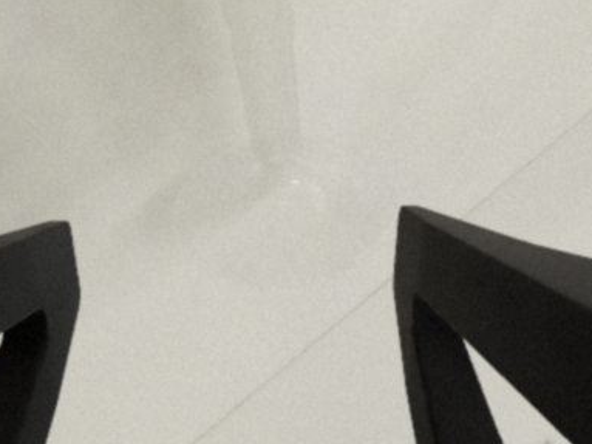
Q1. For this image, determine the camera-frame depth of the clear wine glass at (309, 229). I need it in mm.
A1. 196

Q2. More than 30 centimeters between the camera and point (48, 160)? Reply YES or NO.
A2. NO

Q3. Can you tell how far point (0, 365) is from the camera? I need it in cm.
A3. 9.1

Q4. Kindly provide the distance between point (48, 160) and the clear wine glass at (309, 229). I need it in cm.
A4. 8.0

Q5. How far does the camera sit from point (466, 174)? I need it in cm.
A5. 30.6

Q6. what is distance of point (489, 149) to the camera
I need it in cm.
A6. 30.4

